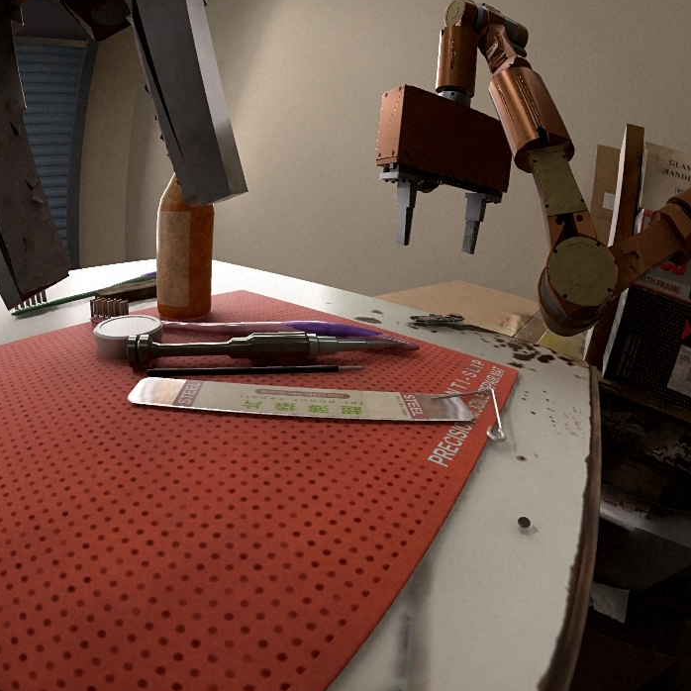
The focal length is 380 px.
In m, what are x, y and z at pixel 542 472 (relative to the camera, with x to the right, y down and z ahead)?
(0.063, 0.040, 0.103)

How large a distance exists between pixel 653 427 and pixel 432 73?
3.530 feet

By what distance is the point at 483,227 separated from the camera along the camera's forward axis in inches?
37.46

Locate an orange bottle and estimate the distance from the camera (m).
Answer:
[181,230], 0.173 m

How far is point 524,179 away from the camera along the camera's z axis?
849 mm

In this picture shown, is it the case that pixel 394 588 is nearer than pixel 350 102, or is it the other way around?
pixel 394 588

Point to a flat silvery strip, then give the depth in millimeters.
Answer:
(253, 400), 120 millimeters

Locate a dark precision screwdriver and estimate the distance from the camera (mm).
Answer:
(237,347), 144 mm

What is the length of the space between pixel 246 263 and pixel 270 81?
0.803 metres

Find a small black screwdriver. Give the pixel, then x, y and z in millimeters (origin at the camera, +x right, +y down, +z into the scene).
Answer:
(304,368), at (-16, 9, 147)

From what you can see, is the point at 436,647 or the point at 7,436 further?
the point at 7,436

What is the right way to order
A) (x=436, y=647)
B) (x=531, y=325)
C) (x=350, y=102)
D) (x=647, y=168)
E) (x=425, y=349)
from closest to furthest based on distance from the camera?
(x=436, y=647)
(x=425, y=349)
(x=647, y=168)
(x=531, y=325)
(x=350, y=102)

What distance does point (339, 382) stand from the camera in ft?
0.474

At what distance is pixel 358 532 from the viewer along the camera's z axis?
0.246 feet

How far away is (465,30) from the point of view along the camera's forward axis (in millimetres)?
293

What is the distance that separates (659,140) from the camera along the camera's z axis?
23.48 inches

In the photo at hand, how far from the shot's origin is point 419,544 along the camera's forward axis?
0.073m

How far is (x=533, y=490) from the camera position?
0.095m

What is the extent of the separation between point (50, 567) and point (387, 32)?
141.4cm

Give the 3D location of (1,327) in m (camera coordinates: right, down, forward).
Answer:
(-0.205, -0.012, 0.158)

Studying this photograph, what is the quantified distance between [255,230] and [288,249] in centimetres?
21.2
